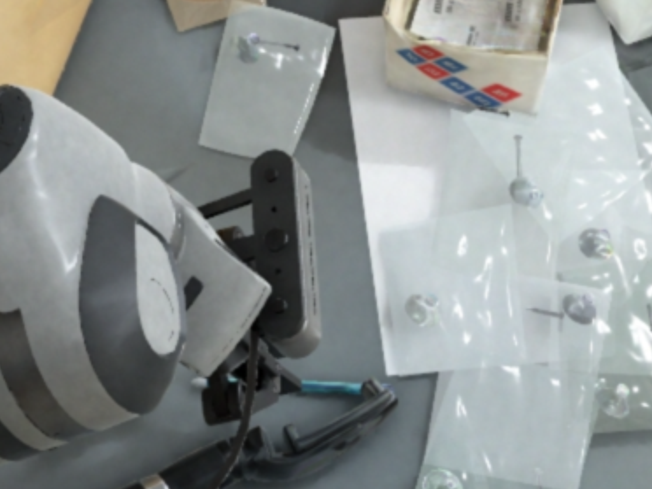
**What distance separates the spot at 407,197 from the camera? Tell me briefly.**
It's roughly 1.275 m from the lens.

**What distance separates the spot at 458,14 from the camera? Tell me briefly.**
It's roughly 1.328 m from the lens.

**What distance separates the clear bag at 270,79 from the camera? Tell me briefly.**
It's roughly 1.303 m from the lens.

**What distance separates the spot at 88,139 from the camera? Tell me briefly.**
It's roughly 0.873 m from the lens.

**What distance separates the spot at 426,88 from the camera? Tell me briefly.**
It's roughly 1.302 m from the lens.

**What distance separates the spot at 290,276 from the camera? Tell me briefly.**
It's roughly 0.959 m from the lens.

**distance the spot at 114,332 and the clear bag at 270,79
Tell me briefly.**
The distance is about 0.514 m.

